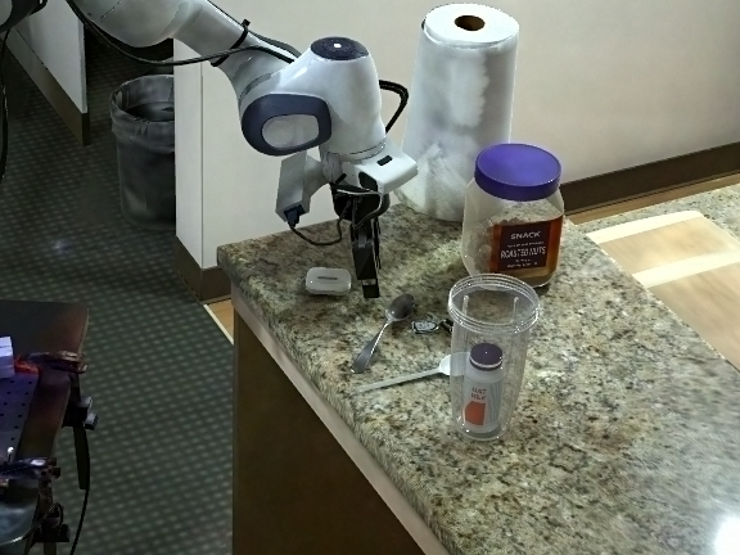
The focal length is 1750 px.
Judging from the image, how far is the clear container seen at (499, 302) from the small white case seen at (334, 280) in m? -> 0.33m
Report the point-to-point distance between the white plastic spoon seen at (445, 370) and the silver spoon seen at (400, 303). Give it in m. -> 0.15m
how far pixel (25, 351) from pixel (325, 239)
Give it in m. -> 0.49m
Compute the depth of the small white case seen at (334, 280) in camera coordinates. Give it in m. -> 2.34m
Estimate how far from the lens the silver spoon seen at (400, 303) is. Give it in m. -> 2.33m
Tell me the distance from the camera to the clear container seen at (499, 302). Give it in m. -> 2.08m
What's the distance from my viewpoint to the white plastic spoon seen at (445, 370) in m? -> 2.21m
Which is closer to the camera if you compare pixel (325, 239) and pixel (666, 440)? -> Pixel (666, 440)
